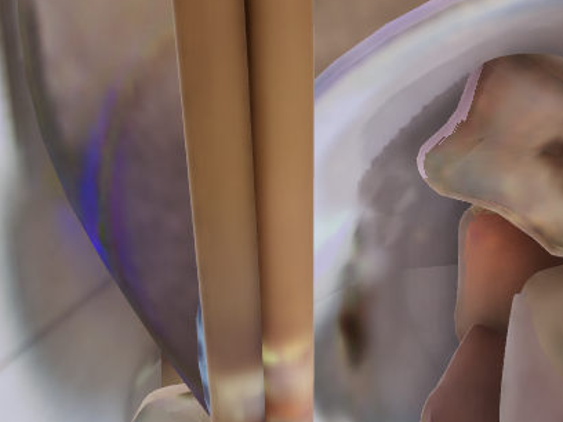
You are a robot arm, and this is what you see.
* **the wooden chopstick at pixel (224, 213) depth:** 57 mm
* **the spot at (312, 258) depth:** 62 mm
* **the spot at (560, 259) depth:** 137 mm
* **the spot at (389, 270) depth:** 159 mm
